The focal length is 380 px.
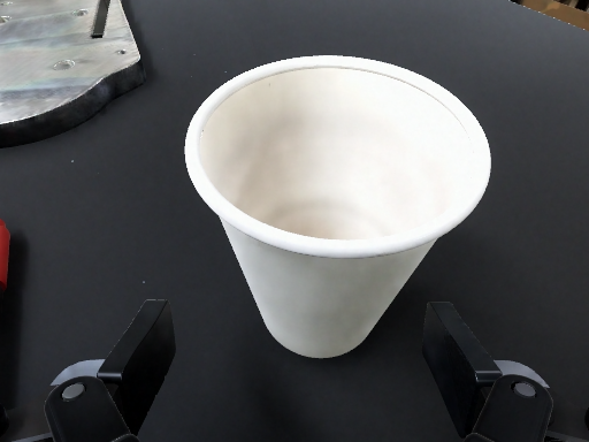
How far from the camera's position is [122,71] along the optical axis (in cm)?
30.7

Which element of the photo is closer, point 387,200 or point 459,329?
point 459,329

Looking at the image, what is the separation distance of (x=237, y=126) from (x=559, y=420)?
0.12 metres

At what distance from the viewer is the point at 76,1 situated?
388 millimetres

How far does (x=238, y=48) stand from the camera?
368 mm

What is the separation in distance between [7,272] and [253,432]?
0.525 feet

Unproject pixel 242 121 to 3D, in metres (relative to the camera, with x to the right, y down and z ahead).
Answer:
(-0.019, -0.037, 0.142)

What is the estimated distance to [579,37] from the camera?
38.2 cm

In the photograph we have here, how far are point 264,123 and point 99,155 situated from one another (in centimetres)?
17.4

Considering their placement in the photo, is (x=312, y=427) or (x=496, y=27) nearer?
(x=312, y=427)

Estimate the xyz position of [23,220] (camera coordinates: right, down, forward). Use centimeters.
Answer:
(-16.4, 0.0, 23.4)

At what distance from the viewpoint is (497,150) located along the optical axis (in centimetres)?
27.4

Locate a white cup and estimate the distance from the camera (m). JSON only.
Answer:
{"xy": [301, 176], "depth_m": 0.177}

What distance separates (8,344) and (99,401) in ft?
0.46

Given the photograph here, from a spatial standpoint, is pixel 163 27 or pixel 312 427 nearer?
pixel 312 427

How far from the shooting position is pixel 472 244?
22.2 cm

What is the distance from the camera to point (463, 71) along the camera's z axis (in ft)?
1.12

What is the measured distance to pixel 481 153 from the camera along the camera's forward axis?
0.11 metres
